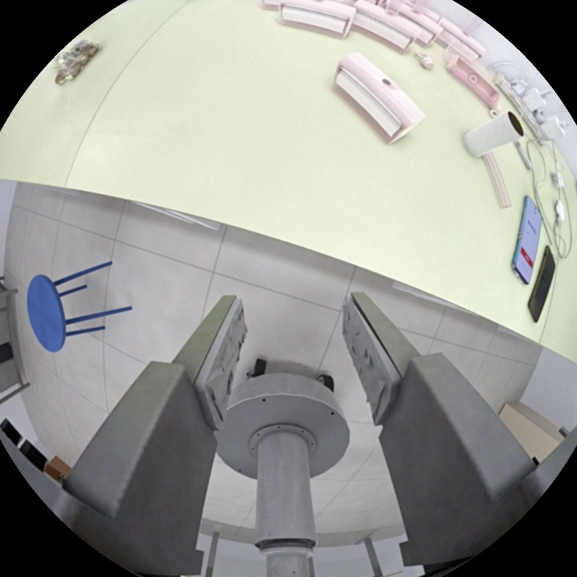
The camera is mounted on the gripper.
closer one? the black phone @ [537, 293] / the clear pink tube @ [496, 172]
The clear pink tube
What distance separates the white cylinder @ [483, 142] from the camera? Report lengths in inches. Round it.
7 in
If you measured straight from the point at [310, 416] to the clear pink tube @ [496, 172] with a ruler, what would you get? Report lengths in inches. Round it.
33 in
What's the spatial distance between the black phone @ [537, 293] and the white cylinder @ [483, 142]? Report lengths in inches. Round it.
13 in
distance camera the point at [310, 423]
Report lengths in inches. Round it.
28 in
